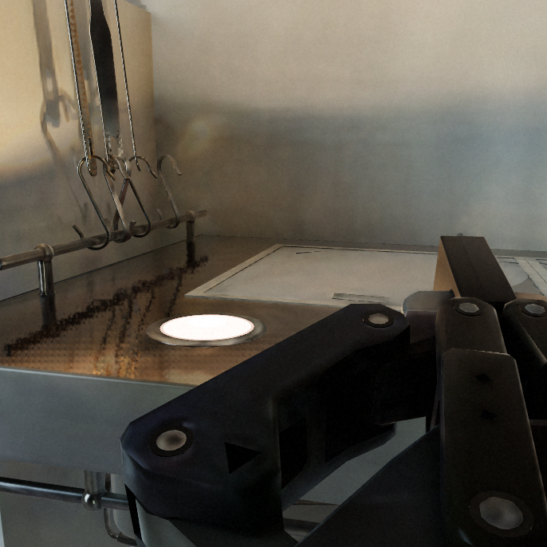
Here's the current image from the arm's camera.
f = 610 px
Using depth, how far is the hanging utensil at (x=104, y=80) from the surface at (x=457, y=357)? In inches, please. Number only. 19.0
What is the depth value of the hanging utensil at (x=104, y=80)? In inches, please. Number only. 20.2
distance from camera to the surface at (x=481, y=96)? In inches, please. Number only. 26.2
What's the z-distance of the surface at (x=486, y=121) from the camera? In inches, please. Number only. 26.3
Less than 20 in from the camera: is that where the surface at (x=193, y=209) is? no
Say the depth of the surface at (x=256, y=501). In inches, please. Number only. 3.1
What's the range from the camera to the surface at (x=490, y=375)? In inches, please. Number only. 3.6
